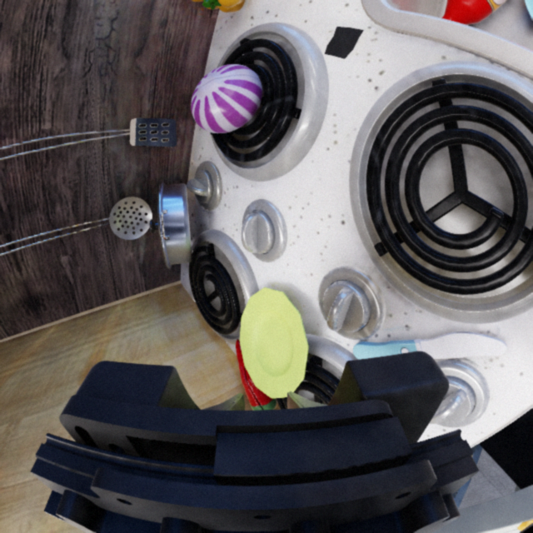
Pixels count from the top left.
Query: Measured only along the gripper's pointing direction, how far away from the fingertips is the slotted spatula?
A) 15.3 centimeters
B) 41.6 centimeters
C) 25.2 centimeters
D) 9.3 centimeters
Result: A
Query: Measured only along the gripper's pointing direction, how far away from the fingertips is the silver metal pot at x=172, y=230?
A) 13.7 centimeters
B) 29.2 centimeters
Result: A
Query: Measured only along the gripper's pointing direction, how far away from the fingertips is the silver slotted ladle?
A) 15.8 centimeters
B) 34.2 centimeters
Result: A
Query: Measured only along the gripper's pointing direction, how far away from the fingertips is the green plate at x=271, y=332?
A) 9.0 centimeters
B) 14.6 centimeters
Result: A
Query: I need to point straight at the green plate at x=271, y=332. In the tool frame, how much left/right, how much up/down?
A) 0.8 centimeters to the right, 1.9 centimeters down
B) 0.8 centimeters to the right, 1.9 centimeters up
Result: A
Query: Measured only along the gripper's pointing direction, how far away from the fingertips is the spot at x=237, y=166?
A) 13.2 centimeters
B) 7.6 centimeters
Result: A
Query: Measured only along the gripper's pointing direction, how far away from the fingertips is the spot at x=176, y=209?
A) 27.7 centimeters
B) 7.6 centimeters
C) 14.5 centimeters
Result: C
